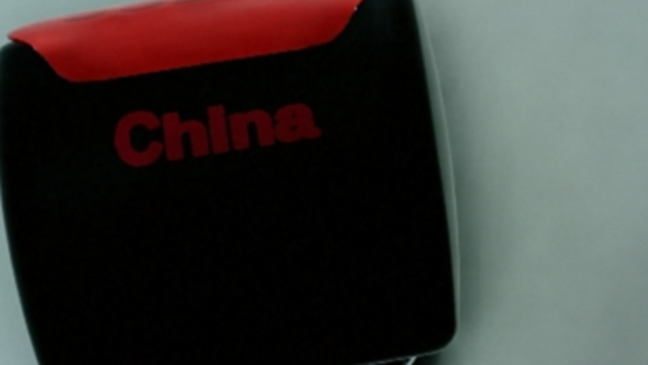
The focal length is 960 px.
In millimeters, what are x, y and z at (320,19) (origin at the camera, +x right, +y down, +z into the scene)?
(0, -18, 105)

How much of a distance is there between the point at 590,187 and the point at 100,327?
0.067 meters

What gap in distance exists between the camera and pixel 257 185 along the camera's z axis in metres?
0.100

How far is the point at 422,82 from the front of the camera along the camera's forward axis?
0.341 ft

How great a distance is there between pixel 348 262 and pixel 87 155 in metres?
0.029

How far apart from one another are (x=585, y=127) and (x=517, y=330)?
0.029 meters

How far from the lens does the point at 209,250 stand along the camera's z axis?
101 millimetres

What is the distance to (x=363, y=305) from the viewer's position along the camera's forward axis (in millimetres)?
102

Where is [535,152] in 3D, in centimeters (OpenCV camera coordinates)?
(2.9, -0.4, 13.0)

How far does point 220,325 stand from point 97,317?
0.013 meters

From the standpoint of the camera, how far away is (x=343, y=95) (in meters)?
0.101

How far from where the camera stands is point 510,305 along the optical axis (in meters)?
0.128

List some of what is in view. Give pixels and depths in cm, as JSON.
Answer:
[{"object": "black seat belt extender", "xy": [207, 205], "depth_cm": 10.1}]

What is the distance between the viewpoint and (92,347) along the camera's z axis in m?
0.103

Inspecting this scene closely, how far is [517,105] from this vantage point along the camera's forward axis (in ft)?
0.432

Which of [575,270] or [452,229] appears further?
[575,270]

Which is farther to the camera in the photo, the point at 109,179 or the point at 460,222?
the point at 460,222
